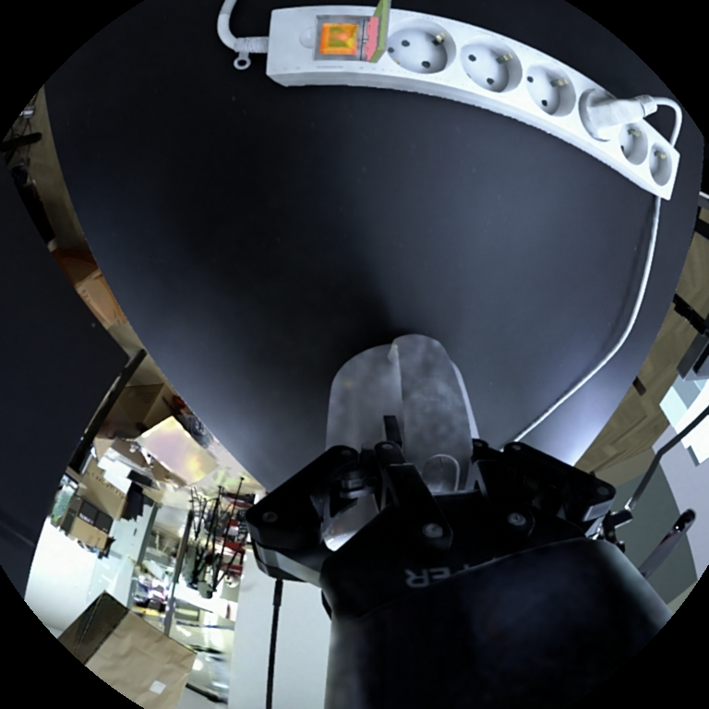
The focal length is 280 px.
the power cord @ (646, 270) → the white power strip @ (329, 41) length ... 13.3 inches
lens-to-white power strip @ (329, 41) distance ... 3.4 inches
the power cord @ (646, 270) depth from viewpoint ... 6.8 inches
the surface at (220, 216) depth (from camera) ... 7.5 inches
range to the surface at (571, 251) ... 7.6 inches
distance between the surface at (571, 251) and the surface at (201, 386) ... 17.1 inches
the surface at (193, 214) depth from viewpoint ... 7.4 inches
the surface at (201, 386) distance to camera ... 12.7 inches
